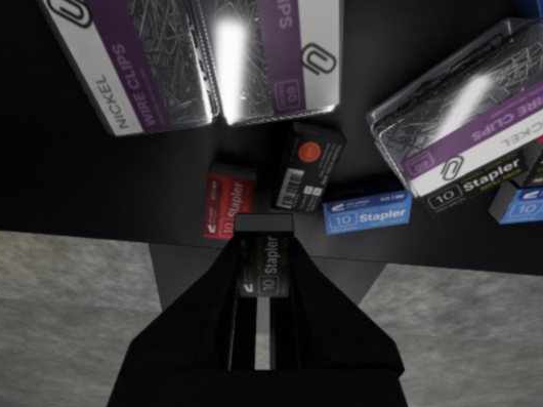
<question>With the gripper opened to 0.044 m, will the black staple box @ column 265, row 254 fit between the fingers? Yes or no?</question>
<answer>Yes</answer>
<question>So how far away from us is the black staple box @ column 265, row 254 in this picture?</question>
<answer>Depth: 13.2 cm.</answer>
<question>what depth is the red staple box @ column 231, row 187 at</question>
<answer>Somewhere near 15.6 cm.</answer>
